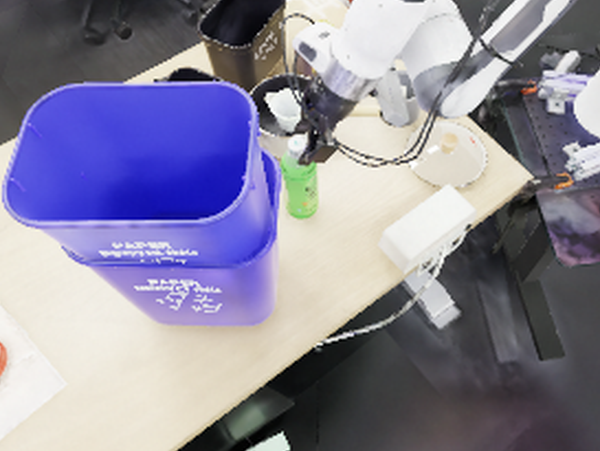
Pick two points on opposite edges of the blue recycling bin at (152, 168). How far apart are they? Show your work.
Real size ~ 29.7 cm
Opposite edges: (6, 172), (263, 172)
Apparent size = 263 - 6 = 257 px
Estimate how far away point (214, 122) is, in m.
0.77
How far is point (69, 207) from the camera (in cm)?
78.0
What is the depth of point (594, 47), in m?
1.40
